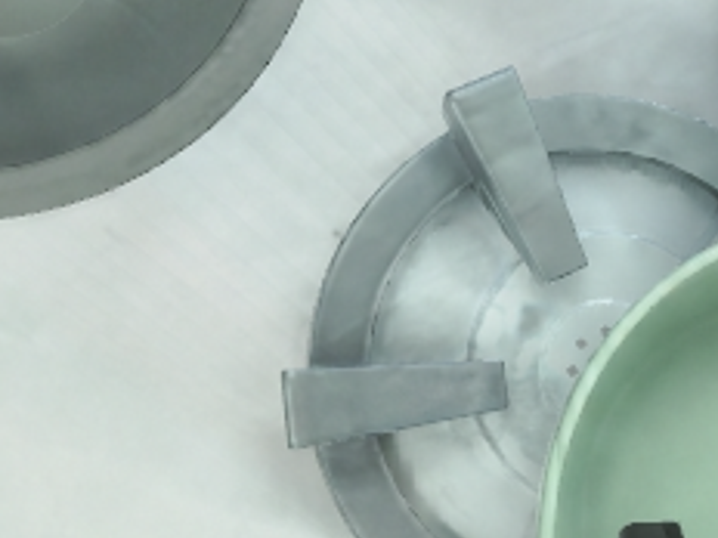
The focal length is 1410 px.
Of pixel x=122, y=23 and pixel x=379, y=471, which sits deeper in the scene?
pixel x=122, y=23
What's the camera's distance to pixel x=428, y=372 (millimetres)?
~301 mm
the depth at pixel x=493, y=418 (millimetres)?
~310 mm
In this picture, how far from the camera is pixel x=385, y=384 (millimetres)?
~300 mm
540 mm — is pixel x=530, y=344 closer than that to the camera? Answer yes or no.
yes
Tell me the distance between the camera and pixel x=385, y=483. Give it in millimetres.
~312 mm
